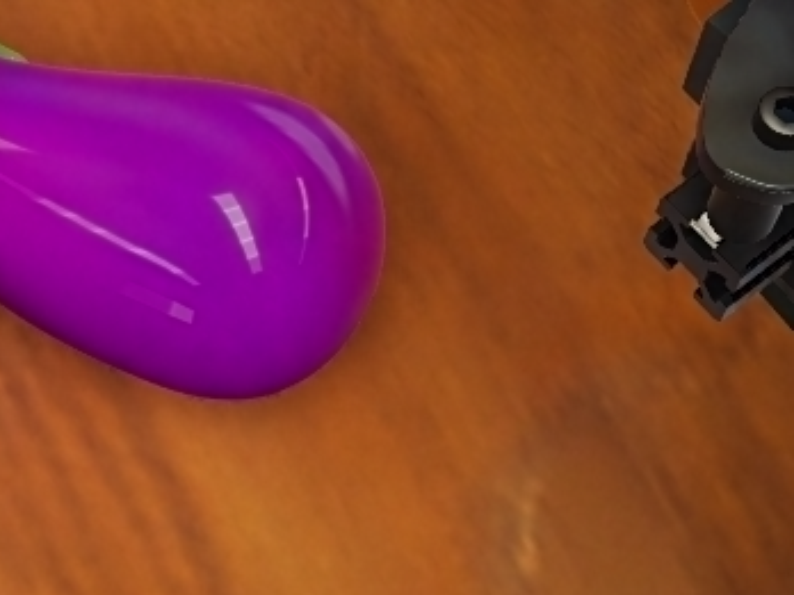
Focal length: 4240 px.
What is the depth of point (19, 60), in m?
0.534
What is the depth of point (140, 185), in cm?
51.0
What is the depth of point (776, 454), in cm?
51.8
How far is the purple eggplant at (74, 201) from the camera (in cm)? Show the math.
Real size ≈ 3.3 cm
Opposite edges: (43, 332), (105, 72)
Apparent size = √((105 − 43)² + (332 − 72)²) = 267 px
Distance from the camera = focal length × real size ÷ apparent size = 4240 × 3.3 ÷ 267 = 52.4 cm
